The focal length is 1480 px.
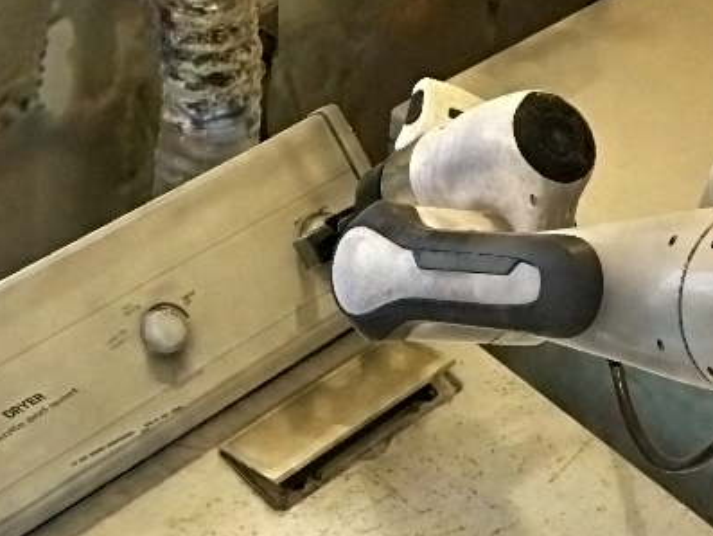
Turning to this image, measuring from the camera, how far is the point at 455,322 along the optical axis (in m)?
0.962

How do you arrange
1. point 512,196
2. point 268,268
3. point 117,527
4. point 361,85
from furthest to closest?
1. point 361,85
2. point 268,268
3. point 117,527
4. point 512,196

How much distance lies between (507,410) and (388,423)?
108mm

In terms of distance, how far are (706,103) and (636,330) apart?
0.744 metres

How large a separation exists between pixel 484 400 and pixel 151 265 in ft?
1.079

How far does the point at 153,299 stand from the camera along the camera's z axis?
1.265m

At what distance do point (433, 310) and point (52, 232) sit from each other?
792mm

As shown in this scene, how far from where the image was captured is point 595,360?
144.9 cm

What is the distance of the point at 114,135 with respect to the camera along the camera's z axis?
64.64 inches

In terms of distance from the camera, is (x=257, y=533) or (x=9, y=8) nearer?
(x=257, y=533)

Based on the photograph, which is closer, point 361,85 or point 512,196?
point 512,196

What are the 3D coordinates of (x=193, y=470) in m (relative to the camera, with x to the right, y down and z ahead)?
(-0.142, 0.176, 1.283)

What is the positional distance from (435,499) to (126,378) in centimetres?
28.5

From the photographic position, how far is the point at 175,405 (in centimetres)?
125.6

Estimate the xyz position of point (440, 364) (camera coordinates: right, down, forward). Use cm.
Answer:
(7.6, 8.7, 134.9)

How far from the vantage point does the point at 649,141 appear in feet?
4.955

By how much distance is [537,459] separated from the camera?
131.3 cm

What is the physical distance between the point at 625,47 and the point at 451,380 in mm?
462

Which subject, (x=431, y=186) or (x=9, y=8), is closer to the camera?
(x=431, y=186)

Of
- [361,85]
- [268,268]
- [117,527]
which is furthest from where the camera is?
[361,85]

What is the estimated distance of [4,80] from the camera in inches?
58.35

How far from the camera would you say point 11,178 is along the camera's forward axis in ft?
5.134

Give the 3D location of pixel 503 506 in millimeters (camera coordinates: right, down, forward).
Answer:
(126, 204, 1275)
